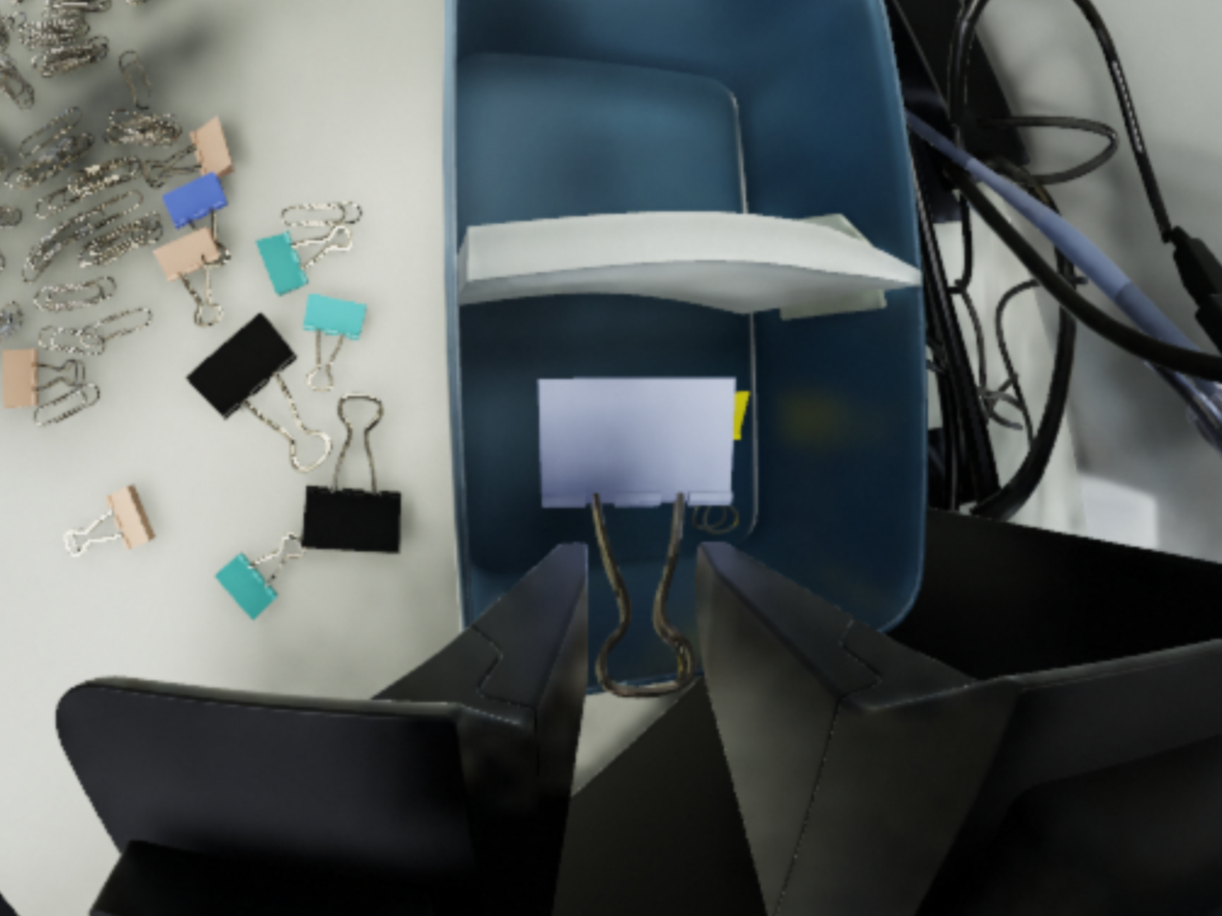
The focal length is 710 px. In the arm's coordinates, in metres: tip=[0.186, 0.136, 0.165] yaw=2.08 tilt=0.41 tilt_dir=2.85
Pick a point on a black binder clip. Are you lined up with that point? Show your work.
Black binder clip: at (244, 363)
Spot straight below the gripper: (479, 483)
Offset right in the image ≈ -0.080 m
Offset up in the image ≈ 0.043 m
Image right, in the arm's axes = (cos(yaw), sin(yaw)) = (cos(2.08), sin(2.08)) = (-0.487, 0.873)
Image up, in the arm's axes = (-sin(yaw), cos(yaw)) = (-0.873, -0.487)
Move = offset right × image right + offset up × image up = -0.080 × (-0.487, 0.873) + 0.043 × (-0.873, -0.487) = (0.001, -0.091) m
New position = tip + move = (0.186, 0.136) + (0.001, -0.091) = (0.187, 0.045) m
Distance to move = √(0.001² + (-0.091)²) = 0.091 m
Lined up (within 0.02 m)? 0.091 ≥ 0.02, so no
